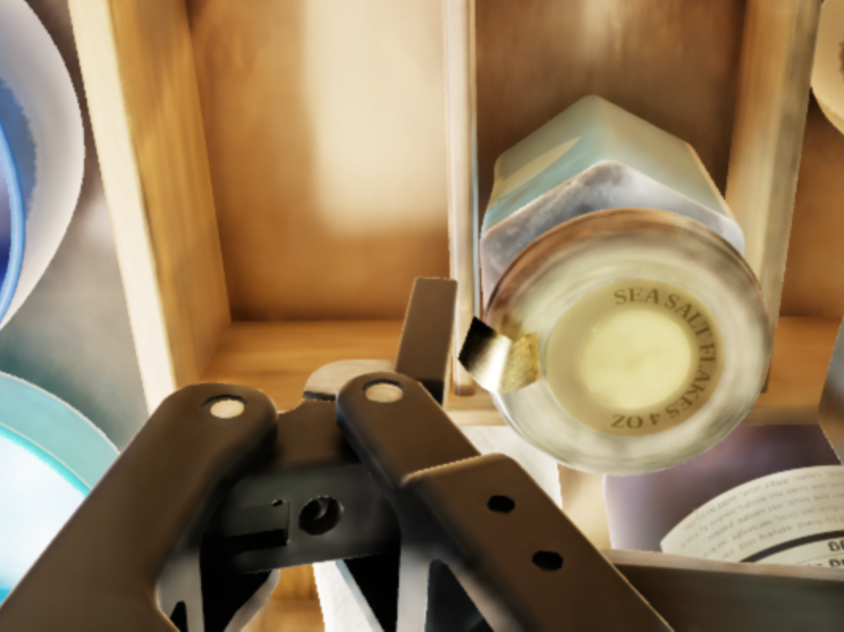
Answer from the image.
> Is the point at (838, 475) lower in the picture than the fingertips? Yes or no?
yes
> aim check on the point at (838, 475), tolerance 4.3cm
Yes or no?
no
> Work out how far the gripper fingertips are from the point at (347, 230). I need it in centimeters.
9.1
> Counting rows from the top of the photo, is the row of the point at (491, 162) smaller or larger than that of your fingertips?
smaller
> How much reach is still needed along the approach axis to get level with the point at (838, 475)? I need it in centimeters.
0.8
